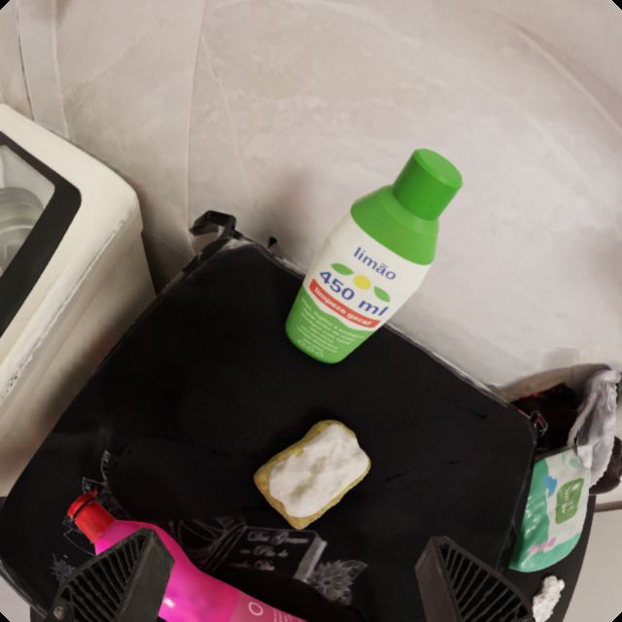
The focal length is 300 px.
1. How much distance lies between point column 418, row 344 and the yellow sponge located at column 312, row 461, point to point (cm)?
19.3 centimetres
2. At what distance from the camera does the yellow sponge located at column 312, row 461 appear (cm)?
22.2 centimetres
3. Checking: how far is point column 107, row 68 from my camera right now (cm)?
29.0 centimetres
